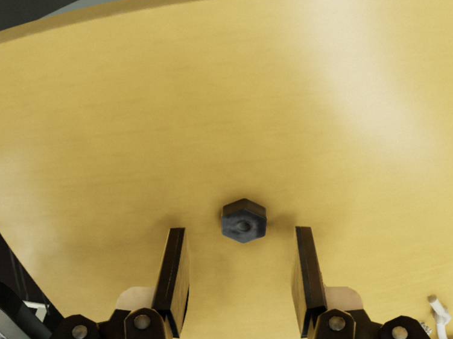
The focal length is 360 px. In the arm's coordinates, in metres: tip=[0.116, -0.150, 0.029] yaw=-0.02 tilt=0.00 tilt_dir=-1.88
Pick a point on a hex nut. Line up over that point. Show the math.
Hex nut: pixel (243, 224)
Where the gripper would land: (240, 235)
Gap right in the picture: about 0.002 m
Gap up in the picture: about 0.002 m
Picture right, in the arm's axes = (cos(yaw), sin(yaw)) = (cos(-0.02), sin(-0.02)) = (1.000, -0.020)
Picture up, in the arm's axes = (-sin(yaw), cos(yaw)) = (0.020, 1.000)
Move = gap right * picture right + gap up * picture up = 0.002 * (1.000, -0.020) + 0.002 * (0.020, 1.000) = (0.002, 0.002) m
Target = tip + move = (0.116, -0.150) + (0.002, 0.002) = (0.118, -0.148) m
Length of the move = sqrt(0.002^2 + 0.002^2) = 0.003 m
Lined up already (within 0.02 m)? 0.003 < 0.02, so yes
